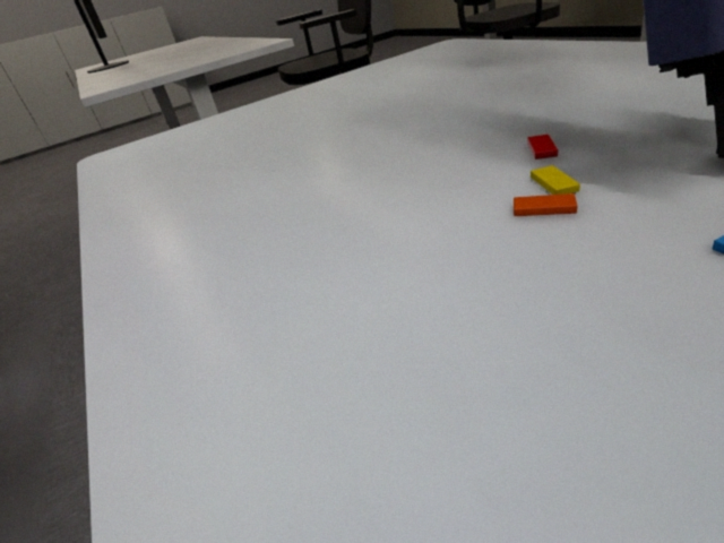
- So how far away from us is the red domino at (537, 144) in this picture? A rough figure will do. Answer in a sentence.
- The depth of the red domino at (537, 144) is 43cm.
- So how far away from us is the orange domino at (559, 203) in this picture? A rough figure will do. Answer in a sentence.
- The depth of the orange domino at (559, 203) is 33cm.
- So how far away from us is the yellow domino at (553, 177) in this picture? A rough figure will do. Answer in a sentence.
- The depth of the yellow domino at (553, 177) is 37cm.
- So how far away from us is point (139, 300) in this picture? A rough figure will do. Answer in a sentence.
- The depth of point (139, 300) is 35cm.
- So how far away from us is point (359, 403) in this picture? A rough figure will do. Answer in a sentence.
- The depth of point (359, 403) is 23cm.
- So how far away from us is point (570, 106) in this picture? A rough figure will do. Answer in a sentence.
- The depth of point (570, 106) is 51cm.
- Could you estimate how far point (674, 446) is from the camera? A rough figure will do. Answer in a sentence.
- The distance from the camera to point (674, 446) is 18cm.
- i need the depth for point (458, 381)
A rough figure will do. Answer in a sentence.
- Along the camera's viewing axis, point (458, 381) is 22cm out.
